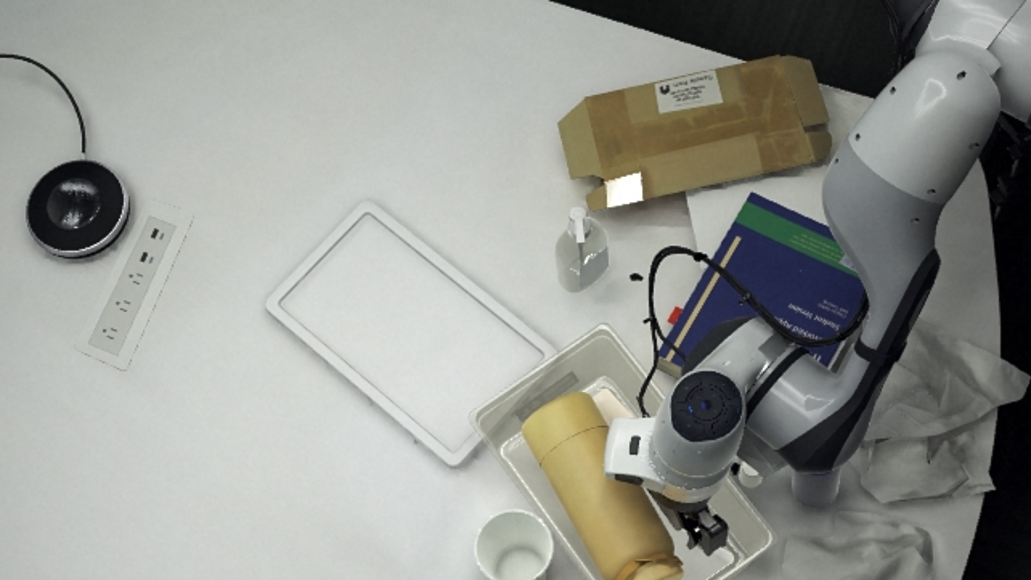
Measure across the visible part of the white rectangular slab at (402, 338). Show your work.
Physical size ≈ 19.6 cm
Edges: (358, 391), (460, 271)
Size in pixels = sqrt((460 - 358)^2 + (391 - 271)^2) = 157 px
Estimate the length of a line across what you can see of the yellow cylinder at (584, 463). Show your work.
Physical size ≈ 20.7 cm
Edges: (549, 401), (637, 558)
Size in pixels = sqrt((637 - 549)^2 + (558 - 401)^2) = 180 px
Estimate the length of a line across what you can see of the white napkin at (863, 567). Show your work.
Physical size ≈ 16.4 cm
Edges: (782, 567), (931, 567)
Size in pixels = 931 - 782 = 149 px
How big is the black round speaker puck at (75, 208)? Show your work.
Physical size ≈ 13.6 cm
Edges: (26, 208), (129, 208)
Size in pixels = 129 - 26 = 103 px
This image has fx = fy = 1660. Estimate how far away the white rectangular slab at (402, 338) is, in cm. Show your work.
Depth = focal length * physical size / size in pixels = 1660 * 19.6 / 157 = 207.2 cm
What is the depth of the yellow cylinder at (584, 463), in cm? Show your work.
Depth = focal length * physical size / size in pixels = 1660 * 20.7 / 180 = 190.9 cm
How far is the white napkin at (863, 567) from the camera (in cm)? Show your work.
Depth = focal length * physical size / size in pixels = 1660 * 16.4 / 149 = 182.7 cm
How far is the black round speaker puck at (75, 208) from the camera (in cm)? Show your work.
Depth = focal length * physical size / size in pixels = 1660 * 13.6 / 103 = 219.2 cm
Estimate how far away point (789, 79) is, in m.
2.013
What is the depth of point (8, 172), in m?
2.182
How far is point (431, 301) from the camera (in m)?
2.035
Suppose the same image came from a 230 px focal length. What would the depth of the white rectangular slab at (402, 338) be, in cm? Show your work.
Depth = focal length * physical size / size in pixels = 230 * 19.6 / 157 = 28.7 cm
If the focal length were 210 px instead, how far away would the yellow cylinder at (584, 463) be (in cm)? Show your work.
Depth = focal length * physical size / size in pixels = 210 * 20.7 / 180 = 24.1 cm
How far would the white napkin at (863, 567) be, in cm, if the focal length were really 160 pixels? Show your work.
Depth = focal length * physical size / size in pixels = 160 * 16.4 / 149 = 17.6 cm
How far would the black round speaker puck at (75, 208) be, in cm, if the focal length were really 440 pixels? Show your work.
Depth = focal length * physical size / size in pixels = 440 * 13.6 / 103 = 58.1 cm
